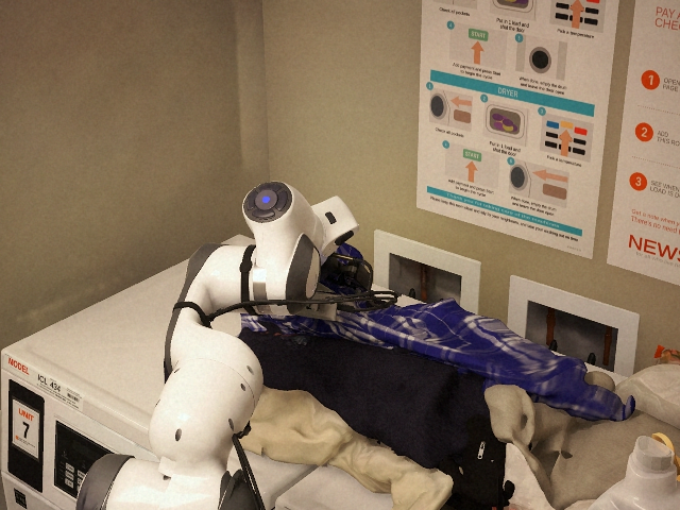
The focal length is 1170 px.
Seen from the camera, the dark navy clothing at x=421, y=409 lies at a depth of 6 ft.
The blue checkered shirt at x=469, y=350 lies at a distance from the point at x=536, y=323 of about 2 ft.
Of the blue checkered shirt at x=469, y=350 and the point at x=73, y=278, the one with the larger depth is the point at x=73, y=278.
